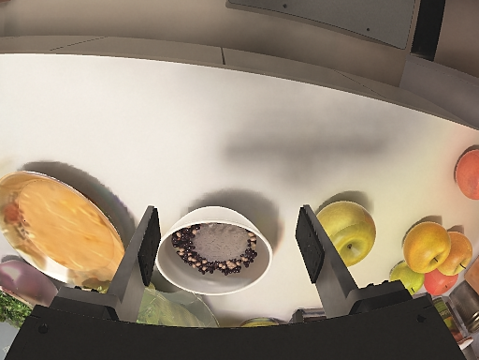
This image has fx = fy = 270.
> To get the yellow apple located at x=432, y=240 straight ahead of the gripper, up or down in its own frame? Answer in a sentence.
Shift down.
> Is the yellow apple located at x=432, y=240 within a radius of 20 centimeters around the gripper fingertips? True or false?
false
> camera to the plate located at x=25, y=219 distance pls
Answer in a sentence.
It's roughly 30.3 centimeters from the lens.
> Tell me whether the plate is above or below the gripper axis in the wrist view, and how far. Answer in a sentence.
You need 9.8 centimeters down.
